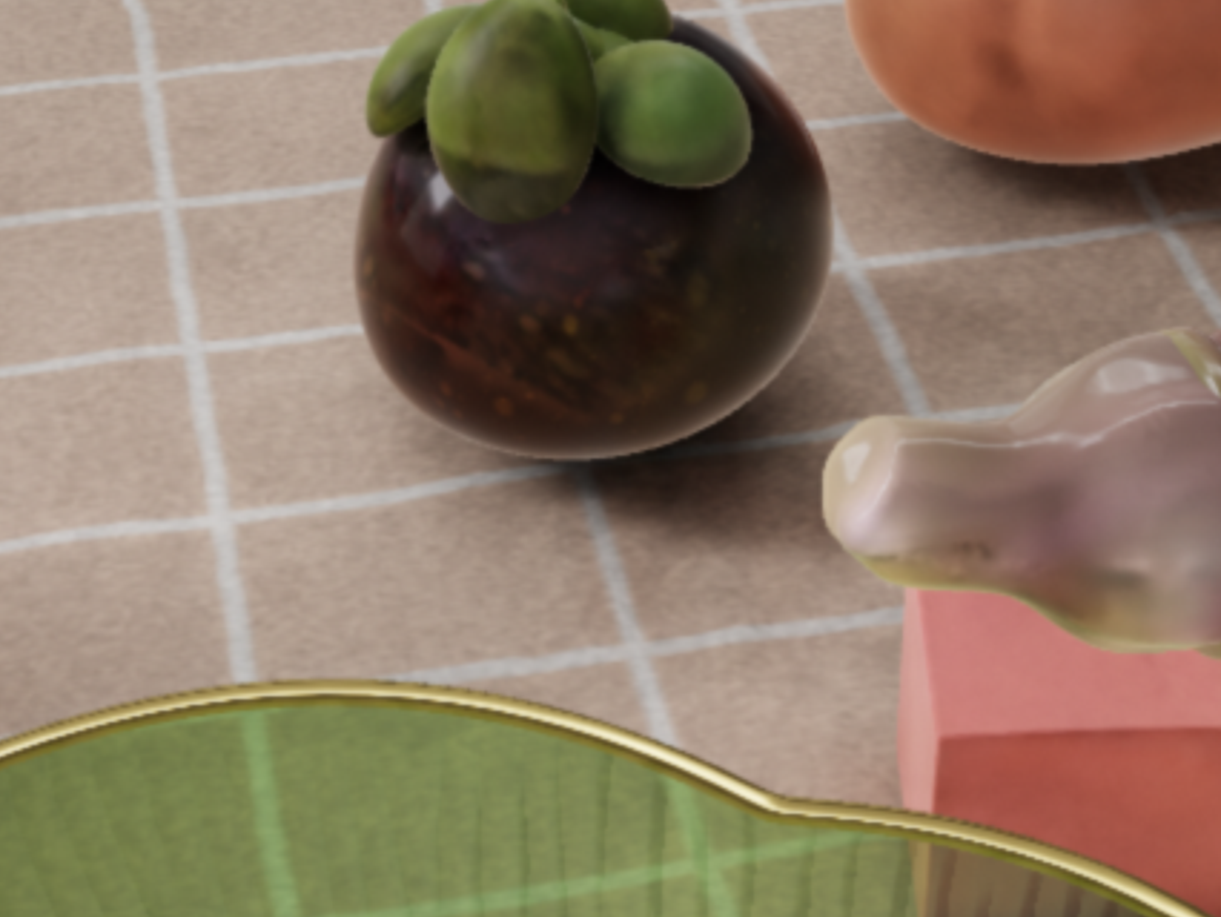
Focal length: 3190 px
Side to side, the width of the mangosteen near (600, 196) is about 0.06 m.
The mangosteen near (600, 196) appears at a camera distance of 0.39 m.
